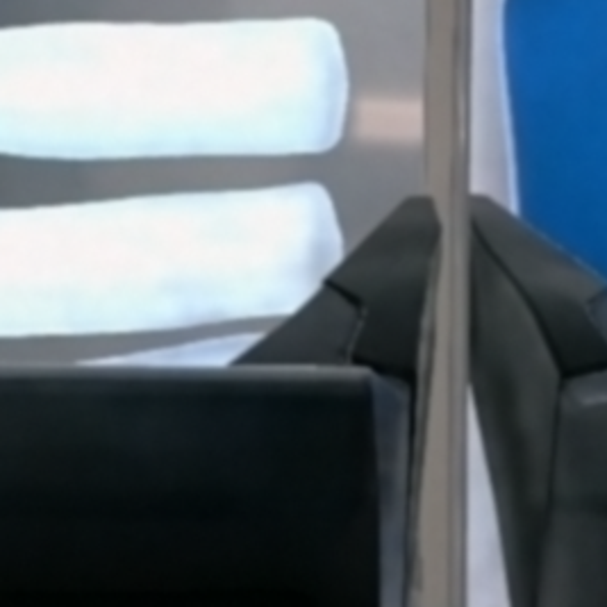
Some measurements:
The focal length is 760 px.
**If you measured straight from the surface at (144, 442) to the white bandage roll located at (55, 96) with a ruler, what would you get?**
12.3 centimetres

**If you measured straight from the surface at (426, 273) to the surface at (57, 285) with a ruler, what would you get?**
9.1 centimetres

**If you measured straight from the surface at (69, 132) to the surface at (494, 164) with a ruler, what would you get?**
10.8 centimetres

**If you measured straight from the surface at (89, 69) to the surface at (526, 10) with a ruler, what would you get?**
8.9 centimetres

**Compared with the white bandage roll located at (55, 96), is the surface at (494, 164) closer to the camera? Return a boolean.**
false

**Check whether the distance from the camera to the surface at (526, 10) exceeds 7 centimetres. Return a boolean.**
true

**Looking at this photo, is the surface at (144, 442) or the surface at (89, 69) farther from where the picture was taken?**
the surface at (89, 69)

